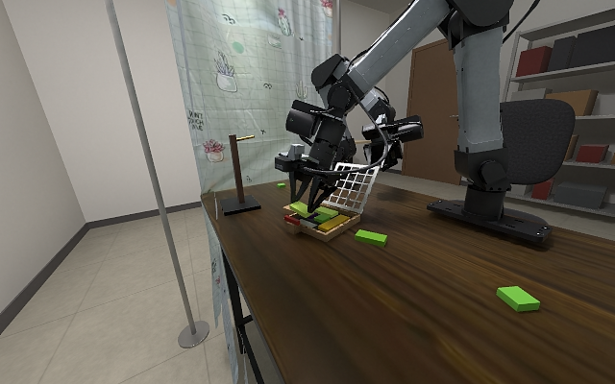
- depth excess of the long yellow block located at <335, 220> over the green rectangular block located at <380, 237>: 7 centimetres
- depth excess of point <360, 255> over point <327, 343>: 15 centimetres
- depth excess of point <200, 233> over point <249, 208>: 150 centimetres
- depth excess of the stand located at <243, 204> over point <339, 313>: 36 centimetres
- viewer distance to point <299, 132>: 48 centimetres
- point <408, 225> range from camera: 48 centimetres
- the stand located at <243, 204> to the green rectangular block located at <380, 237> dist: 39 centimetres
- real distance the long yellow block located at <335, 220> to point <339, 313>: 24 centimetres
